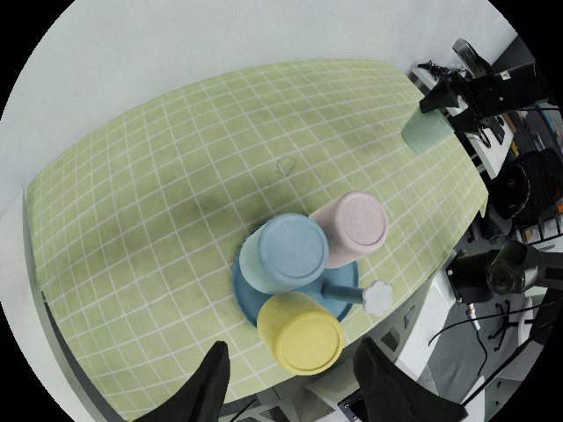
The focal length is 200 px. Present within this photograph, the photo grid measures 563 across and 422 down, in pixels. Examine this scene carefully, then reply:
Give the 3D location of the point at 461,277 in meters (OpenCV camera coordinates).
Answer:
(0.335, 0.124, 0.260)

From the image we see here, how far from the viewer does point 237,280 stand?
262mm

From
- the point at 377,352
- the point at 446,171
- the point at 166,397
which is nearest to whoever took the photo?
the point at 377,352

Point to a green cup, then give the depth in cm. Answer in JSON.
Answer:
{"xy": [422, 133], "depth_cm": 25.8}

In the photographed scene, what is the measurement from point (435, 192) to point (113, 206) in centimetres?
65.2

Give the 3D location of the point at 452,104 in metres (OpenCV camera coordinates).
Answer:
(0.229, -0.143, 0.177)

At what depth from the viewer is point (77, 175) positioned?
0.265 m

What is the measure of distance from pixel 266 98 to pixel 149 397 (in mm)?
597

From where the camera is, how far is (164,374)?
0.197 m

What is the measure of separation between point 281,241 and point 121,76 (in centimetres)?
43.7

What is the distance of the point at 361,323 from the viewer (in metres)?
0.267

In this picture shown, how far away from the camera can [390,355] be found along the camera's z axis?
1.112 feet

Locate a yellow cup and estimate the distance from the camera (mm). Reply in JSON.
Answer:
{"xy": [301, 334], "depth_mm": 131}

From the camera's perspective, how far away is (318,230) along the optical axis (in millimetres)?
159

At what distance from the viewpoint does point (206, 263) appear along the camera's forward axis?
10.44 inches

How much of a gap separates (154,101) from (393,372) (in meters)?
0.533

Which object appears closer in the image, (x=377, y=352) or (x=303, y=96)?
(x=377, y=352)

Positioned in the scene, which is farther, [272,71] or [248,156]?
[272,71]

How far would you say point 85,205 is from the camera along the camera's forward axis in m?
0.253
